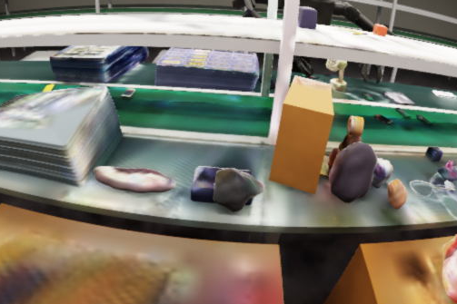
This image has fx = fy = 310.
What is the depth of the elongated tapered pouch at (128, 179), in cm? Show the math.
Physical span ≈ 25.3 cm
Edge pixels: (95, 178), (175, 182)
Apparent span = sqrt((175 - 95)^2 + (182 - 178)^2) = 80 px
Distance = focal length * physical span / apparent span = 310 * 25.3 / 80 = 98.0 cm
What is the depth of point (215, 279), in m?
0.701
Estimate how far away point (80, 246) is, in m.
0.768
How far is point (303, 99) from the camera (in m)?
0.852
